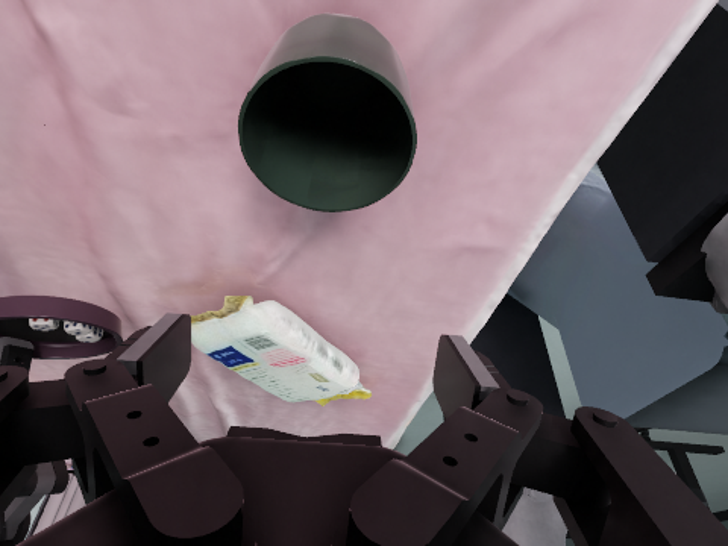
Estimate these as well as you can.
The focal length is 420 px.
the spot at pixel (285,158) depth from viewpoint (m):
0.214
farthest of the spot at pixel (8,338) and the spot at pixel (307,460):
spot at pixel (8,338)
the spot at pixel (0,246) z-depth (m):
0.341
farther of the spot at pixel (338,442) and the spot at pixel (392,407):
spot at pixel (392,407)
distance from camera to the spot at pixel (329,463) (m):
0.077
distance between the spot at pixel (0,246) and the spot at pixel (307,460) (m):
0.402
